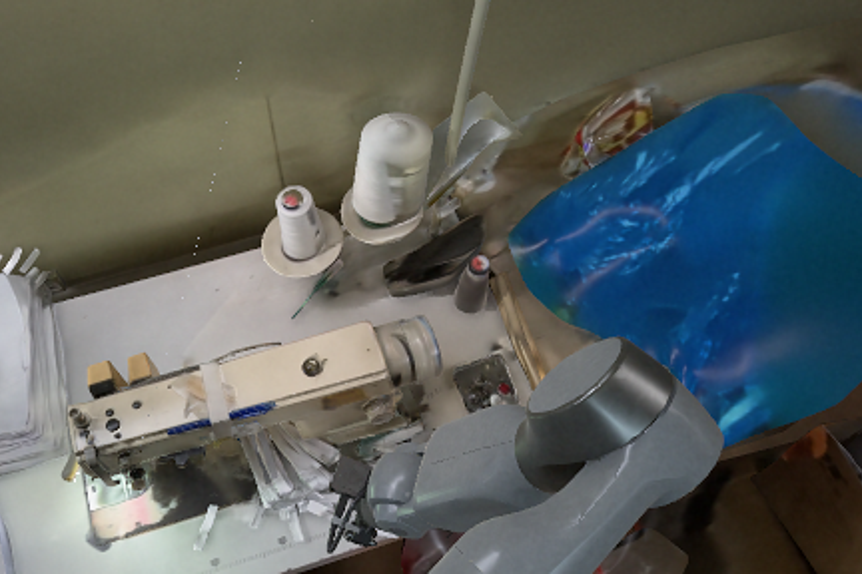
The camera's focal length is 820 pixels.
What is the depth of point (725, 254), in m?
1.30
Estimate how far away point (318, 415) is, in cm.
113.4
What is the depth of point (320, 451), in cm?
120.1
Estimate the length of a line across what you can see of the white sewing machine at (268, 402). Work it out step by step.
Actual span ~ 44.9 cm
Edge pixels: (78, 460), (412, 360)
Span in the image = sqrt((412 - 78)**2 + (460 - 360)**2) = 349 px
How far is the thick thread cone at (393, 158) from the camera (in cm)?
130.5
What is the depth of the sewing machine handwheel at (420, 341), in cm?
114.5
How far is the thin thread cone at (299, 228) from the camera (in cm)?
129.6
